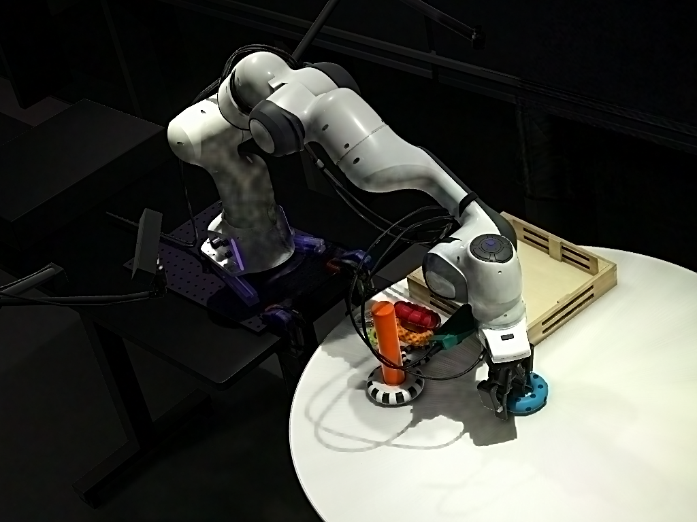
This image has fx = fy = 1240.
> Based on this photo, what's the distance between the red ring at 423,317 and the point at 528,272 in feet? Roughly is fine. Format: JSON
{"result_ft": 1}
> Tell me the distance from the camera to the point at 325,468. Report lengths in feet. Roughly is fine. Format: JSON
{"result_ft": 7}
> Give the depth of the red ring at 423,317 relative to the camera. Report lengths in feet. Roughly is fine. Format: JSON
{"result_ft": 8}
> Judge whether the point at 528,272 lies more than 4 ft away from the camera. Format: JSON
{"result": true}
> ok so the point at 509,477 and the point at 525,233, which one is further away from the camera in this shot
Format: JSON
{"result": "point at 525,233"}
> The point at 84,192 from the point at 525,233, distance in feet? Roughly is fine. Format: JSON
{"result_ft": 4}
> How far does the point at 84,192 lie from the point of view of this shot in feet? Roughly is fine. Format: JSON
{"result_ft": 10}
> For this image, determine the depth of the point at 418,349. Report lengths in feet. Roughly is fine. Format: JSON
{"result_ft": 8}
